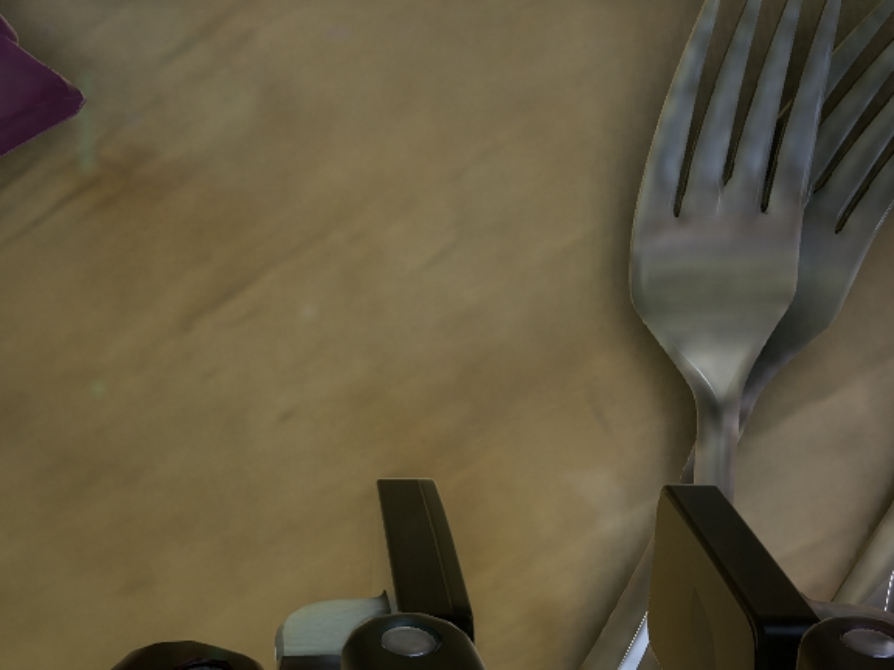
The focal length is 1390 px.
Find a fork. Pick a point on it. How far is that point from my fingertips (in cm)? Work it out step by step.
Where the fingertips would meet: at (542, 551), depth ≈ 17.0 cm
Fork: at (719, 328), depth ≈ 21.9 cm
Forward = object depth - fingertip depth = 21.9 - 17.0 = 4.9 cm
Right of the fingertips ≈ 3.5 cm
Down from the fingertips ≈ -2.8 cm
Distance = sqrt(forward^2 + right^2 + down^2) = sqrt(4.9^2 + 3.5^2 + (-2.8)^2) = 6.6 cm
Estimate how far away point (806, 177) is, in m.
0.211
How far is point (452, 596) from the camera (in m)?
0.136
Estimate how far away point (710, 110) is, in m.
0.201
